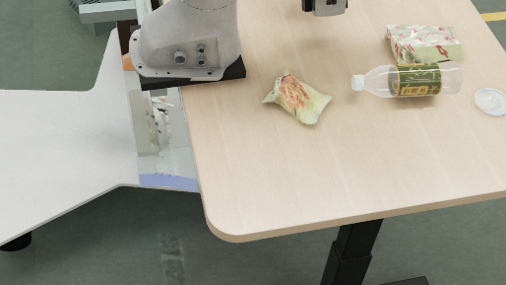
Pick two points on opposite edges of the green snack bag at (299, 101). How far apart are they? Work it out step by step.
Physical size ~ 10.4 cm
Opposite edges: (274, 85), (319, 113)
Size in pixels = sqrt((319 - 274)**2 + (113 - 85)**2) = 53 px
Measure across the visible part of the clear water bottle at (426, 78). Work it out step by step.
Physical size ~ 18.9 cm
Opposite edges: (364, 82), (462, 77)
Size in pixels = sqrt((462 - 364)**2 + (82 - 77)**2) = 98 px
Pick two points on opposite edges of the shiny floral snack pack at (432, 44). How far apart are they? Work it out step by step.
Physical size ~ 14.3 cm
Opposite edges: (390, 44), (460, 44)
Size in pixels = 460 - 390 = 70 px
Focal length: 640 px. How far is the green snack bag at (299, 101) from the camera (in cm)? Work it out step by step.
Depth = focal length * physical size / size in pixels = 640 * 10.4 / 53 = 125.6 cm
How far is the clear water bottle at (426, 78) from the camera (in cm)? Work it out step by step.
Depth = focal length * physical size / size in pixels = 640 * 18.9 / 98 = 123.4 cm
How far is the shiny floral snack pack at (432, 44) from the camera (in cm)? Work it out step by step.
Depth = focal length * physical size / size in pixels = 640 * 14.3 / 70 = 130.7 cm
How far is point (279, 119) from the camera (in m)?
1.19
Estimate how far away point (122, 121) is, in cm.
184.6
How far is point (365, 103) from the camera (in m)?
1.24
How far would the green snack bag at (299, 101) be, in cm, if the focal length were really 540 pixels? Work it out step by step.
Depth = focal length * physical size / size in pixels = 540 * 10.4 / 53 = 106.0 cm
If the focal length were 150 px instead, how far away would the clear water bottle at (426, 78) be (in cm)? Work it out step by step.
Depth = focal length * physical size / size in pixels = 150 * 18.9 / 98 = 28.9 cm
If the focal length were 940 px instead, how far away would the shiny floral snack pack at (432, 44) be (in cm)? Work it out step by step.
Depth = focal length * physical size / size in pixels = 940 * 14.3 / 70 = 192.0 cm
